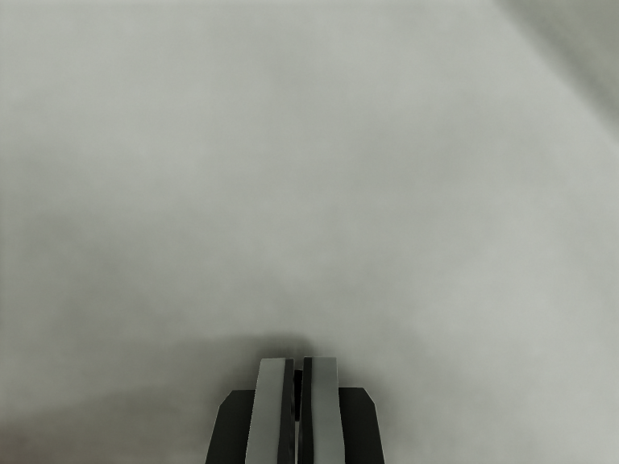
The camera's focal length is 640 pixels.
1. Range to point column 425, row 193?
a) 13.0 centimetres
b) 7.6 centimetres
a) 13.0 centimetres
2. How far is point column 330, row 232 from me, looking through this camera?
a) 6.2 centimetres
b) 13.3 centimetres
b) 13.3 centimetres
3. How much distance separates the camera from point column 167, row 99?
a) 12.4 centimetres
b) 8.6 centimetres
a) 12.4 centimetres
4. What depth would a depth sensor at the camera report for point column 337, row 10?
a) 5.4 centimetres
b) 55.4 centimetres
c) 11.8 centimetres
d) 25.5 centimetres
c) 11.8 centimetres
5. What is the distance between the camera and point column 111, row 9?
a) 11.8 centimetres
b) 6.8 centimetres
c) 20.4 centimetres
a) 11.8 centimetres
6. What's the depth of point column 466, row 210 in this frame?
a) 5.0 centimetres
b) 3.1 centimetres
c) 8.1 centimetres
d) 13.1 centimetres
d) 13.1 centimetres
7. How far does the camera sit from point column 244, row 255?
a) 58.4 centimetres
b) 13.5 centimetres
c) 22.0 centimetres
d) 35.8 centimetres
b) 13.5 centimetres
